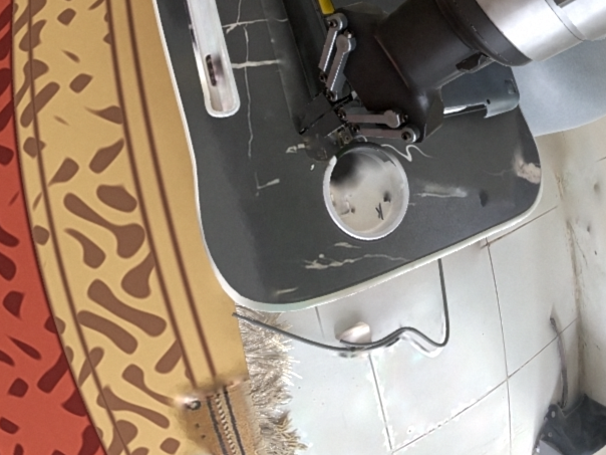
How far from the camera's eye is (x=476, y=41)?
13.3cm

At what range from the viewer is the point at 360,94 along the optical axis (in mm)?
223

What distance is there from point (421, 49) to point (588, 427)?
119.1cm

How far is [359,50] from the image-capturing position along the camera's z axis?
0.663 feet

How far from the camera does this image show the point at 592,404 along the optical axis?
83.6 cm

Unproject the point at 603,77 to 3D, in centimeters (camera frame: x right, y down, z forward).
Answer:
(58.3, -27.0, 52.7)

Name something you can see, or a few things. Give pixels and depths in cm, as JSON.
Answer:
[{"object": "dark grey angular fragment", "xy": [589, 421], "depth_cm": 79.1}]

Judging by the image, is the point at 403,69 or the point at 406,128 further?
the point at 406,128

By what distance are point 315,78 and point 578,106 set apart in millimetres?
529

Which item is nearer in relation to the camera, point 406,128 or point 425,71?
point 425,71

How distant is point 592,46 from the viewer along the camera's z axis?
0.517 m

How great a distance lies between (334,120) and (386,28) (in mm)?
90

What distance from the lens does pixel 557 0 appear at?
3.40 inches

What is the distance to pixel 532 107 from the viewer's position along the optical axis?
1.798 feet

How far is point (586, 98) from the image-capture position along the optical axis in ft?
1.683

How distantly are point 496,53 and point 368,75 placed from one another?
0.088 m

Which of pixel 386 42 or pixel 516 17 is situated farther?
pixel 386 42

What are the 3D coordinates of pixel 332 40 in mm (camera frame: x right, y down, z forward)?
(19, -109, 204)
